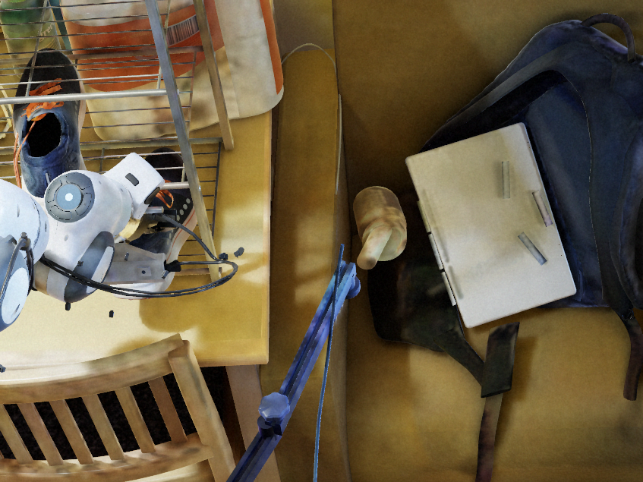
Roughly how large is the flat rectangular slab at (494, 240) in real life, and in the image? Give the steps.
Physical size ≈ 29.9 cm
Edges: (463, 139), (517, 312)
Size in the image = √((517 - 463)² + (312 - 139)²) = 181 px
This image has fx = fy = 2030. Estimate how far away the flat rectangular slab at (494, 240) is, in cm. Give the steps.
Distance = focal length · physical size / size in the image = 2030 · 29.9 / 181 = 335.3 cm
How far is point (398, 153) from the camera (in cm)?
349.7
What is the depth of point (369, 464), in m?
3.344
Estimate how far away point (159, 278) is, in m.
2.827
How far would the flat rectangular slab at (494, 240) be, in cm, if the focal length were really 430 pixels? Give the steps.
Distance = focal length · physical size / size in the image = 430 · 29.9 / 181 = 71.0 cm
